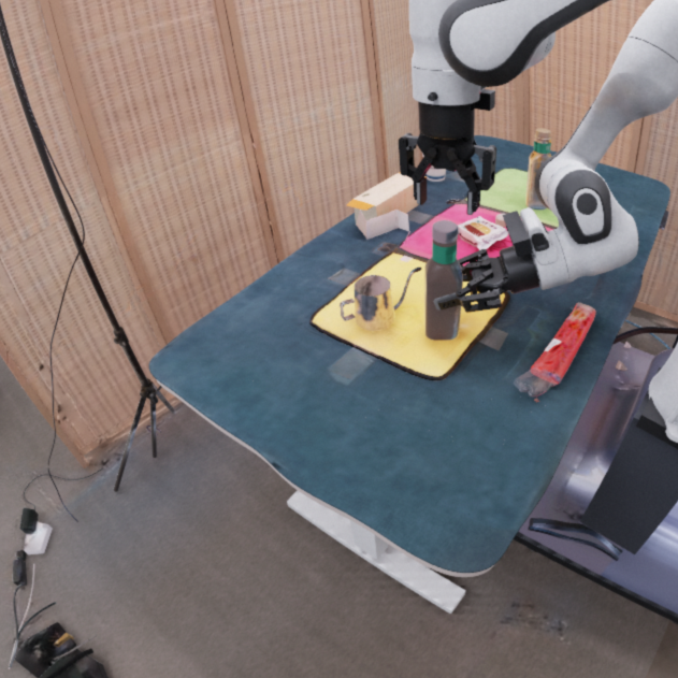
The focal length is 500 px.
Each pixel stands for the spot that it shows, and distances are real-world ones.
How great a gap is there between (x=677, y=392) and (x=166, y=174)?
4.507 feet

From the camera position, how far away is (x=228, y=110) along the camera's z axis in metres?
1.402

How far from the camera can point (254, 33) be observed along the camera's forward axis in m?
1.310

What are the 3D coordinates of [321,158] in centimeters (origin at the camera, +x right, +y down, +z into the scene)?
(-6.1, -63.0, 167.9)

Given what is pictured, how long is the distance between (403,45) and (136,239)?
4.239 ft

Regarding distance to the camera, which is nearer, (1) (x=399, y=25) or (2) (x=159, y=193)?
(2) (x=159, y=193)

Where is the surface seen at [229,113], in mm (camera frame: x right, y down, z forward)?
(-335, -692, 1410)

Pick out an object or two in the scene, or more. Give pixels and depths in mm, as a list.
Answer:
- long red plastic package [537,383]: 726 mm
- metal pouring pot [379,300]: 842 mm
- dark brown bottle [435,286]: 771 mm

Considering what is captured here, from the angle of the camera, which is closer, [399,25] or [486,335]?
[486,335]

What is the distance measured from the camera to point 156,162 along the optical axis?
1332mm

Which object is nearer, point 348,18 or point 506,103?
point 348,18

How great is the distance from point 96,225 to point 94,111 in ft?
1.069

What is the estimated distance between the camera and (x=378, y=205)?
1115 mm

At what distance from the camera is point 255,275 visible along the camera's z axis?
1774 millimetres

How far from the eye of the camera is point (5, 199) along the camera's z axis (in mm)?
1078

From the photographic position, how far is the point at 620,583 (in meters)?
0.957

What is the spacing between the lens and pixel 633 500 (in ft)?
2.482

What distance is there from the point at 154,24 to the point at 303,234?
36.23 inches
